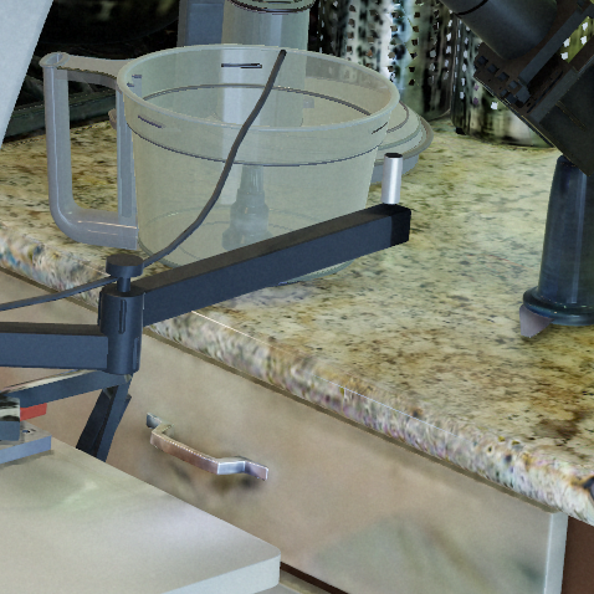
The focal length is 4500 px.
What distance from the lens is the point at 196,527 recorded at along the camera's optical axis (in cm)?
299.2

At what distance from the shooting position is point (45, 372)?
11.314 feet

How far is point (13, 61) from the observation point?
309.5 centimetres

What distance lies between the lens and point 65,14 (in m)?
3.744

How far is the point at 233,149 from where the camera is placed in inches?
104.08

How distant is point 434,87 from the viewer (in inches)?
147.58

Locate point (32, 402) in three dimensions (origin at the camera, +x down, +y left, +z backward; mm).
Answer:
(73, 182, -3109)

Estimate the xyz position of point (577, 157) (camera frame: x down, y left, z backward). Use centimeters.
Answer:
(-10.1, -20.3, -326.0)

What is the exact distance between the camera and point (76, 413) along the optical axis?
11.257 ft

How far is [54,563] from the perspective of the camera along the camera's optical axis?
114.91 inches

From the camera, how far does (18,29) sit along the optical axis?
3.088 m
